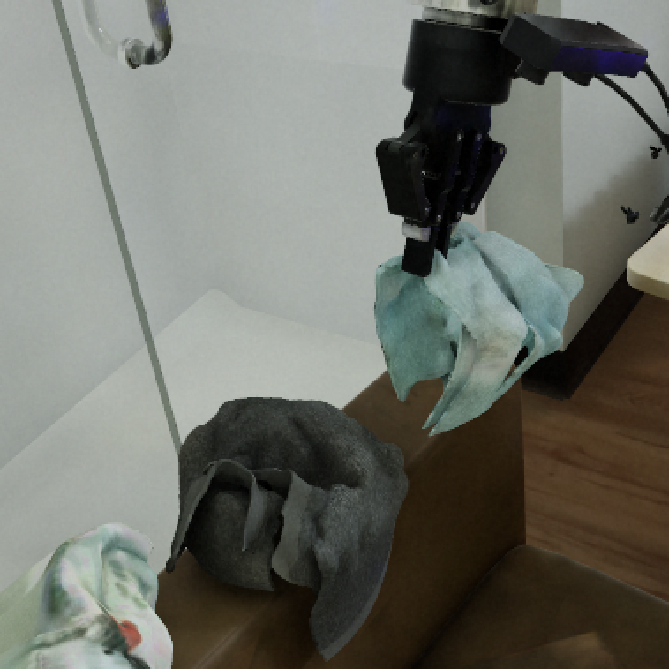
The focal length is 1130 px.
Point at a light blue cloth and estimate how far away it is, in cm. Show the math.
Pixel: (507, 293)
Edges: (388, 372), (536, 257)
Span in pixels = sqrt((536 - 388)^2 + (372 - 257)^2) = 187 px
True span: about 15.1 cm
Distance from the camera = focal length * true span / span in pixels = 1130 * 15.1 / 187 = 91.2 cm
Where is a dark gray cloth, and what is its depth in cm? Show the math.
Pixel: (270, 438)
Edges: (180, 449), (386, 565)
Span in pixels = sqrt((386 - 180)^2 + (565 - 449)^2) = 236 px
True span: about 20.4 cm
Distance from the camera = focal length * true span / span in pixels = 1130 * 20.4 / 236 = 97.7 cm
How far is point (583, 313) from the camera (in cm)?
207.8
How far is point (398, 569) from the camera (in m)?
1.027
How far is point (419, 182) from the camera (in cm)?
76.0
